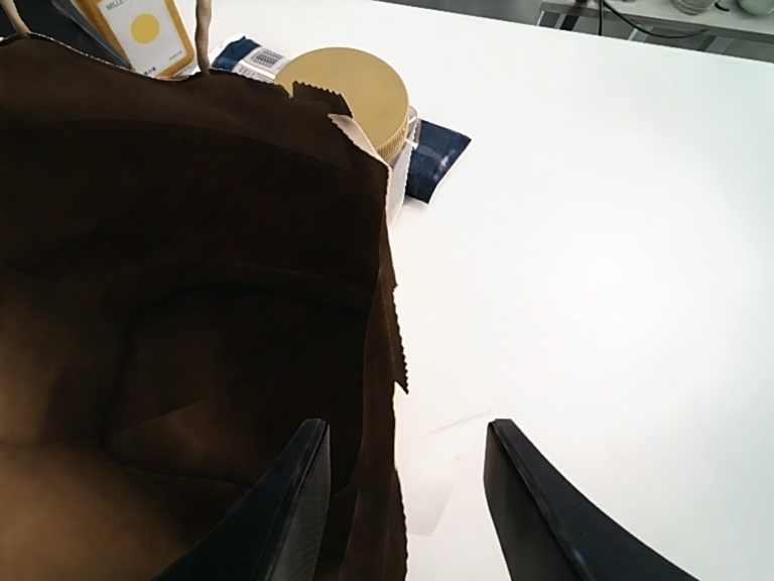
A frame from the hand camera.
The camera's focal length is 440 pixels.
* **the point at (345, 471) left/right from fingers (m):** left by 0.040
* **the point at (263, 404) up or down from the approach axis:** down
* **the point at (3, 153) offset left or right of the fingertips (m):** left by 0.190
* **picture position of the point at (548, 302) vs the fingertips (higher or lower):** higher
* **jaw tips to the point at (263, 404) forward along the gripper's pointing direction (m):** 0.212
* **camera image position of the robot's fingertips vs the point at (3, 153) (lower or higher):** lower
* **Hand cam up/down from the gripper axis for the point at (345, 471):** down
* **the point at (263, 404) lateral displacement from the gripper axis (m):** left by 0.110
